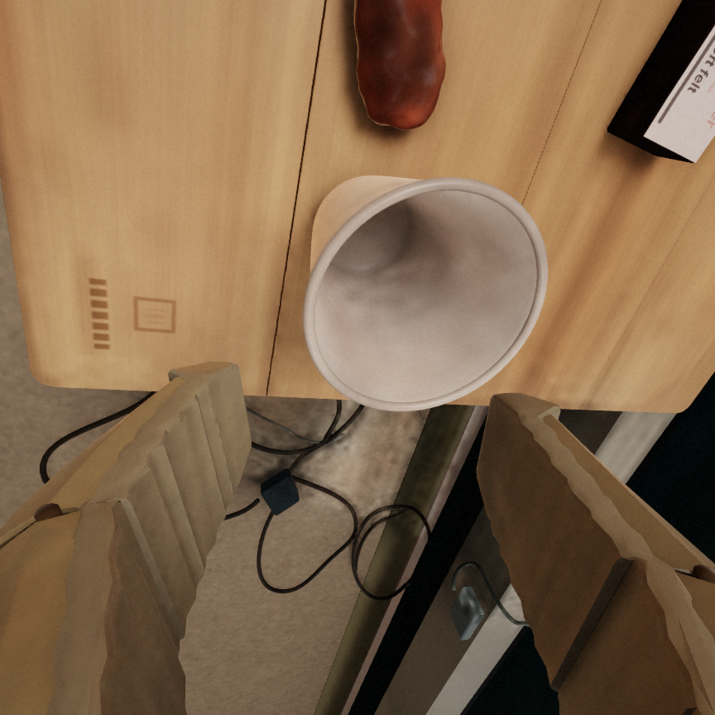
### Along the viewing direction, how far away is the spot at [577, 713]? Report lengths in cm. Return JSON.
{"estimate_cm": 7.2}

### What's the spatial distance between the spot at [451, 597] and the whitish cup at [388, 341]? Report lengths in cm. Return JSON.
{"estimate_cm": 85.9}

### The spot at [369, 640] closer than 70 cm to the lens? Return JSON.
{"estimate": false}

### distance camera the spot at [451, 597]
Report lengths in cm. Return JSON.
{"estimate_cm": 91.1}

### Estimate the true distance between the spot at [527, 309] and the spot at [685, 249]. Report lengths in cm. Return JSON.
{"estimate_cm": 26.0}

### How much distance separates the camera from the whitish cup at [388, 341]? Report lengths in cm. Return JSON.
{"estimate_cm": 23.3}

